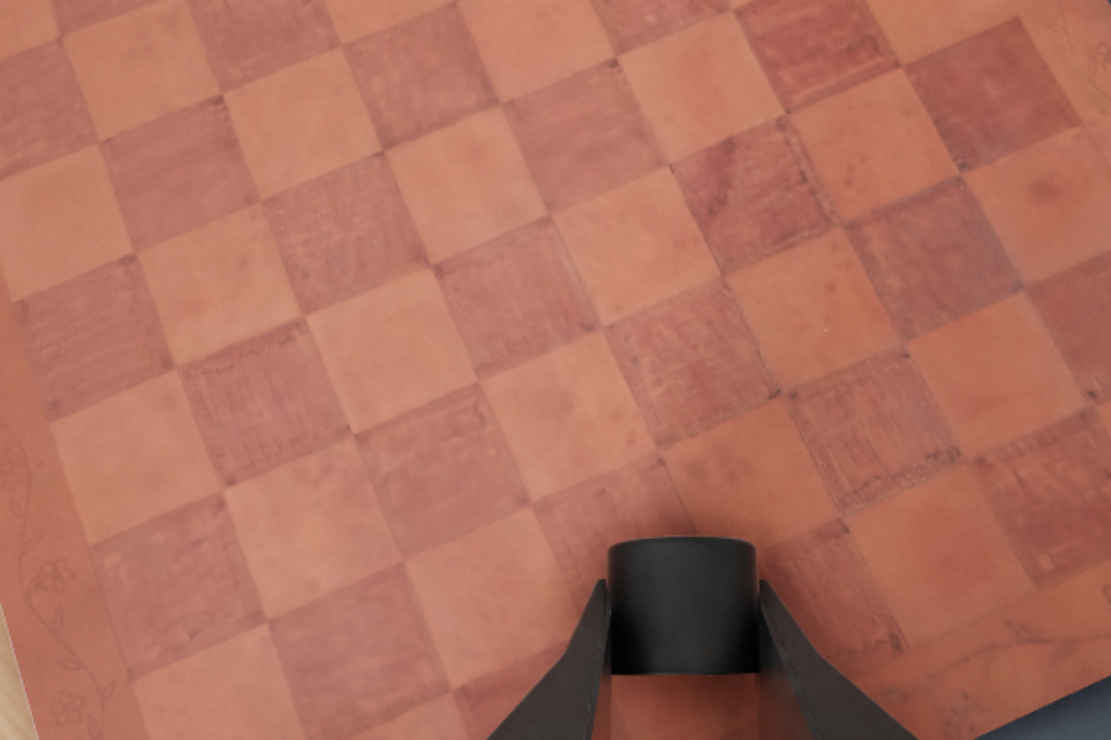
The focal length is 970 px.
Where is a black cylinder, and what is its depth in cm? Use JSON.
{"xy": [703, 629], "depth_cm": 17.0}
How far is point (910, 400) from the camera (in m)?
0.21
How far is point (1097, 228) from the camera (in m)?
0.22
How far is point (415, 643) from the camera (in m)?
0.20
